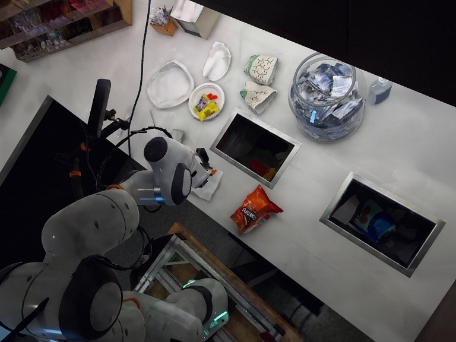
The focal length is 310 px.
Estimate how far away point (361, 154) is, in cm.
99.6
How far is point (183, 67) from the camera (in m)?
1.247
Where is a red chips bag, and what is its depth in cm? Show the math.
Location: (250, 214)
Opposite edges: (238, 227), (269, 199)
Apparent size = sqrt((269 - 238)^2 + (227 - 199)^2) = 42 px
True size: about 13.5 cm
Distance from the camera = focal length * true size / apparent size = 310 * 13.5 / 42 = 99.6 cm
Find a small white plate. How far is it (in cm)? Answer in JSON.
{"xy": [215, 88], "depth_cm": 121.7}
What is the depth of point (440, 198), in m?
0.900
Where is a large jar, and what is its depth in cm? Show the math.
Location: (341, 117)
Opposite edges: (289, 85), (363, 115)
Apparent size = sqrt((363 - 289)^2 + (115 - 85)^2) = 80 px
True size: about 23.3 cm
Distance from the camera = focal length * true size / apparent size = 310 * 23.3 / 80 = 90.3 cm
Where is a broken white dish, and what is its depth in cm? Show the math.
Location: (215, 64)
Opposite edges: (211, 80), (224, 46)
Apparent size = sqrt((224 - 211)^2 + (80 - 46)^2) = 36 px
True size: about 14.5 cm
Distance from the camera = focal length * true size / apparent size = 310 * 14.5 / 36 = 124.9 cm
